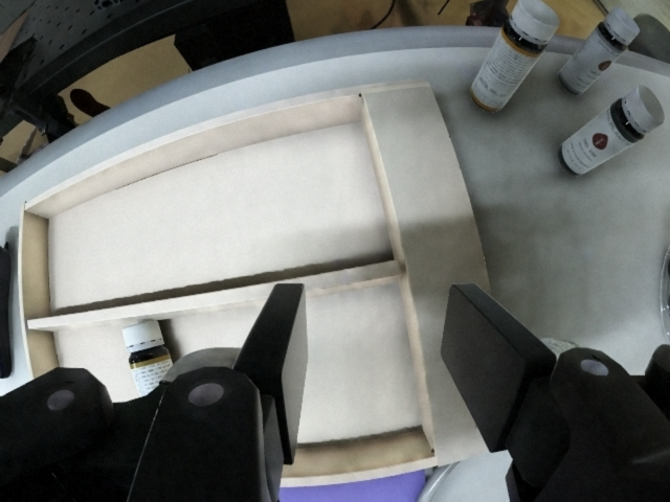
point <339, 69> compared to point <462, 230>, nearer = point <462, 230>
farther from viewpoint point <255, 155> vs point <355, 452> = point <255, 155>
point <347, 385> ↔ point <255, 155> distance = 130 mm
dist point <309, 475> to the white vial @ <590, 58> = 288 mm
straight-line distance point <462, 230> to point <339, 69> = 126 mm
